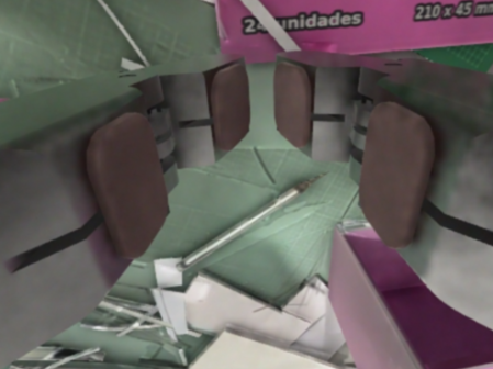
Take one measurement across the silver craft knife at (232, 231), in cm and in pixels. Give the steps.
Physical span ≈ 15.7 cm
Opposite edges: (176, 269), (325, 172)
Apparent span = √((325 - 176)² + (269 - 172)²) = 178 px
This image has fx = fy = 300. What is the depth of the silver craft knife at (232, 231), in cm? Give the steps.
Distance from the camera = focal length · physical span / apparent span = 300 · 15.7 / 178 = 26.5 cm
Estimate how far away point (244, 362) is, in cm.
34.4
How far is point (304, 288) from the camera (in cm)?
31.3
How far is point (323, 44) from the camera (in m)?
0.202
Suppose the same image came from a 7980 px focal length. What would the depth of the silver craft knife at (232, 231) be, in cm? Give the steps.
Distance from the camera = focal length · physical span / apparent span = 7980 · 15.7 / 178 = 703.9 cm
